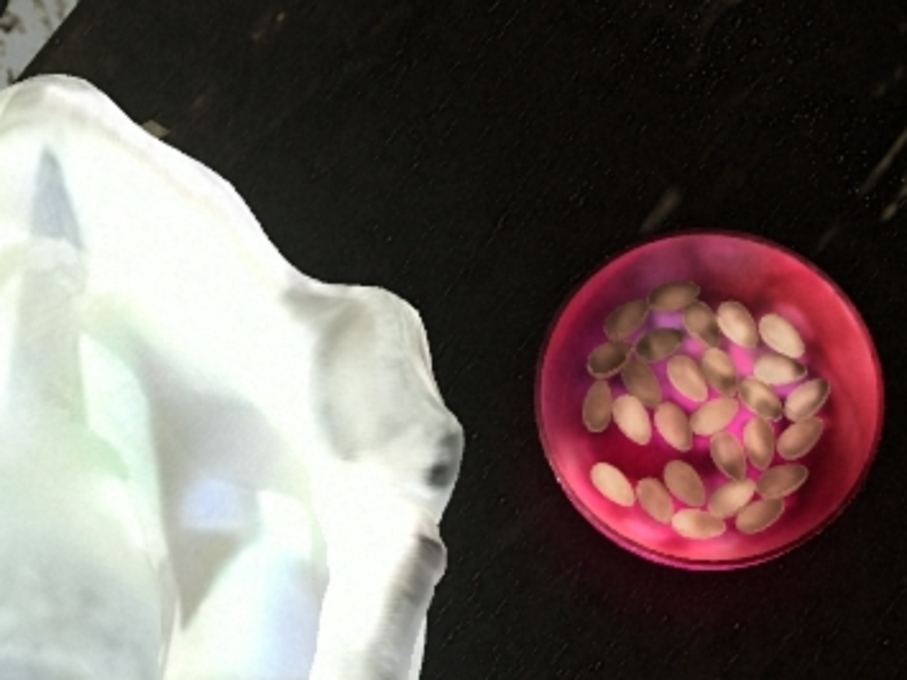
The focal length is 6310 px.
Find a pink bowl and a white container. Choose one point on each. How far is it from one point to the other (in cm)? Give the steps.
Pink bowl: pixel (640, 269), depth: about 222.4 cm
White container: pixel (65, 494), depth: about 210.4 cm
Offset across the image: about 20.9 cm
Depth offset = 222.4 - 210.4 = 12.0 cm
Distance = sqrt(offset across the image^2 + depth offset^2) = sqrt(20.9^2 + 12.0^2) = 24.1 cm
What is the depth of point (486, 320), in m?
2.239
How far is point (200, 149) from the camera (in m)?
2.248
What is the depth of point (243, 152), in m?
2.248
